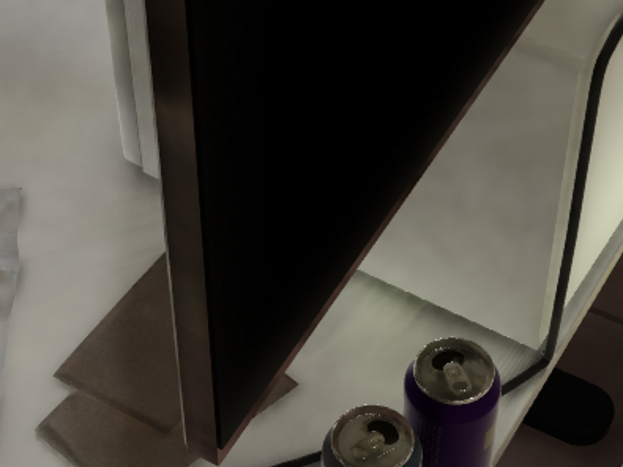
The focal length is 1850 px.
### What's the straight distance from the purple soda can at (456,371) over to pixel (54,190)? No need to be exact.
42 centimeters

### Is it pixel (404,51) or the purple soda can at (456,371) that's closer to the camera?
Pretty sure it's pixel (404,51).

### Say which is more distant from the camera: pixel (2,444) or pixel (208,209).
My answer is pixel (2,444).

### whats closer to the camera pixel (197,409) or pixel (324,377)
Looks like pixel (197,409).

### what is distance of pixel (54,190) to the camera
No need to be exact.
I'd estimate 150 centimeters.

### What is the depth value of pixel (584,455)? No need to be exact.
Roughly 223 centimeters from the viewpoint.

